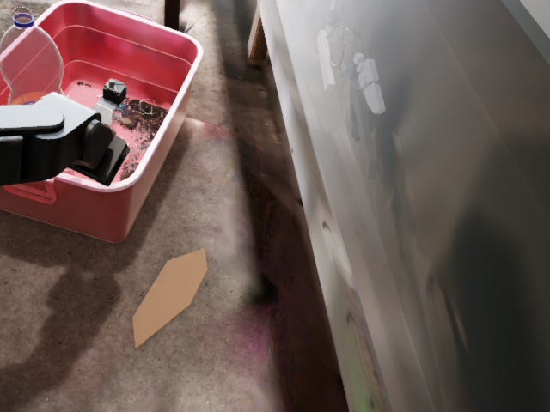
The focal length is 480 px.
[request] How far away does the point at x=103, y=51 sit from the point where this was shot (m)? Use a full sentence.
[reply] From where the picture was taken, the point at x=103, y=51 is about 1.145 m away.
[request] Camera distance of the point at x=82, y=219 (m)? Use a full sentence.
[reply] In camera coordinates, the point at x=82, y=219 has a depth of 0.900 m.
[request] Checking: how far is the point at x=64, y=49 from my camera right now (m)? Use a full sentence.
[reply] The point at x=64, y=49 has a depth from the camera of 1.117 m.
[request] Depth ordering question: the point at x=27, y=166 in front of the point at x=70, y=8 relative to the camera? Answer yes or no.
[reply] yes
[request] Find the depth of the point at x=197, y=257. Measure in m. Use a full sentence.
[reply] The distance between the lens and the point at x=197, y=257 is 0.992 m.
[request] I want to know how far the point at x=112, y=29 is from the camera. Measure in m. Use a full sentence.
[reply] Seen from the camera, the point at x=112, y=29 lies at a depth of 1.103 m.
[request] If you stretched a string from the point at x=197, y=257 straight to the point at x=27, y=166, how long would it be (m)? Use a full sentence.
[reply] The point at x=197, y=257 and the point at x=27, y=166 sit about 0.499 m from each other.
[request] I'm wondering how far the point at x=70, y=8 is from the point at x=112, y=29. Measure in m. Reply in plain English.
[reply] Straight-line distance, the point at x=112, y=29 to the point at x=70, y=8: 0.096 m.
